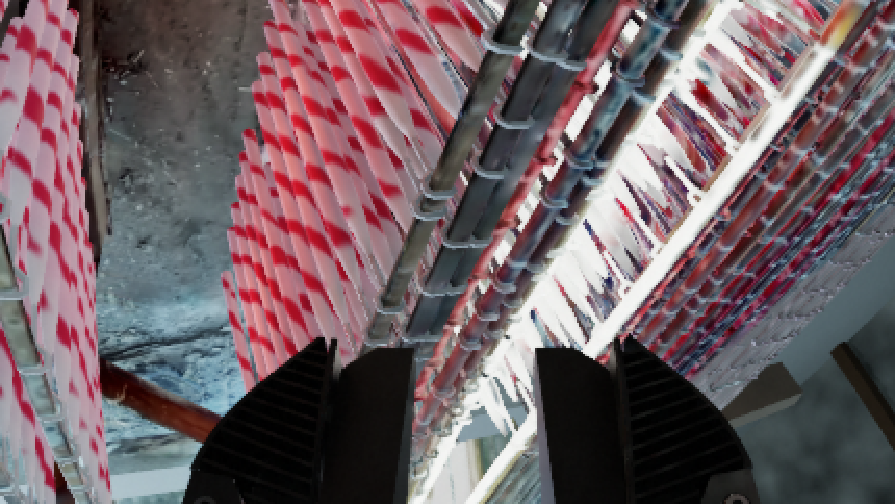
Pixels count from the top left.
[request] On which side, left or right, of the fingers is the grey rod @ (363, 69)?
[reply] left
[request] lateral offset of the spot at pixel (544, 38) from the end effector's fingertips.
[reply] 24 millimeters right
[request] How far does the TCP still need to travel forward to reach the level of the grey rod @ (363, 69)?
[reply] 214 millimeters
[request] The spot at pixel (404, 123): left or right of the hand?
[reply] left
[request] Suppose you drive the end effector forward by 100 millimeters. Would you still come up short of the spot at pixel (404, 123)? Return a boolean.
[reply] true
[request] Forward distance along the gripper's axis, fingertips to the spot at pixel (544, 38)?
[reply] 114 millimeters
